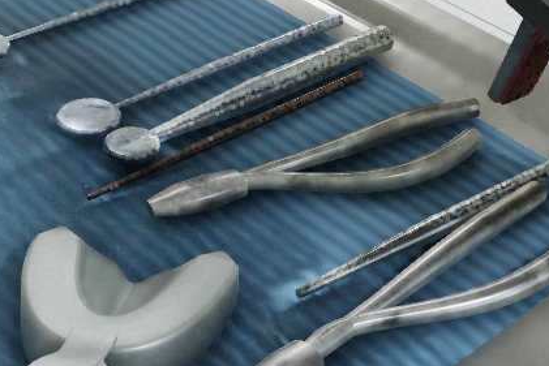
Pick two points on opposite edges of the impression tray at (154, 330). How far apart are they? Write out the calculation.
Actual size: about 5.3 cm
Edge pixels: (20, 320), (207, 349)
Size in the image = sqrt((207 - 20)^2 + (349 - 320)^2) = 189 px
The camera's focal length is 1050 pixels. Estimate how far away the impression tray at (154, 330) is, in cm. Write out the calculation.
Distance = focal length * actual size / size in the image = 1050 * 5.3 / 189 = 29.4 cm
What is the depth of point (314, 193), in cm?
37.4
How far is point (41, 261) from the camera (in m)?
0.315
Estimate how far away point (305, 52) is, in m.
0.453
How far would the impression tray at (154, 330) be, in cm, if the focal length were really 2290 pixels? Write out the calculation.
Distance = focal length * actual size / size in the image = 2290 * 5.3 / 189 = 64.2 cm
